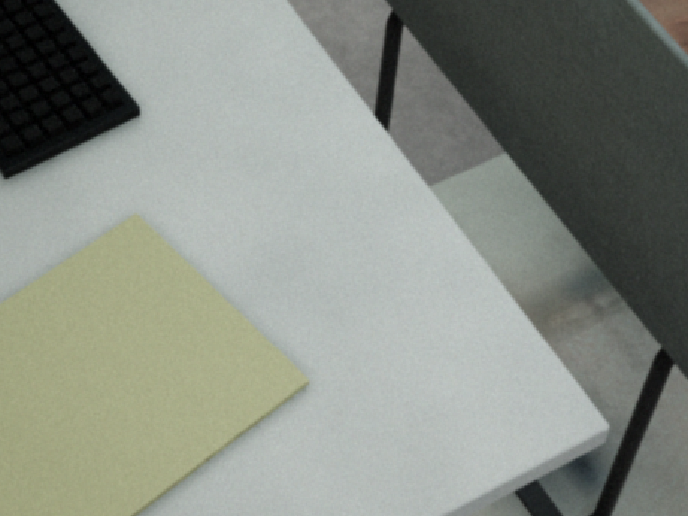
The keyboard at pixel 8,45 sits 1.61 m from the camera.
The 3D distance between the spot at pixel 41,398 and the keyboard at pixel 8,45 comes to 0.35 m.
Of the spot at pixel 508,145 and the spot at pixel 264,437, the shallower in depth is the spot at pixel 264,437.
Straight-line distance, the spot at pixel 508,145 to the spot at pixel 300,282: 0.54 m.
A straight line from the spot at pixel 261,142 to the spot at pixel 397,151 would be 0.12 m long.
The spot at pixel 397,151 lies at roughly 1.59 m from the camera.
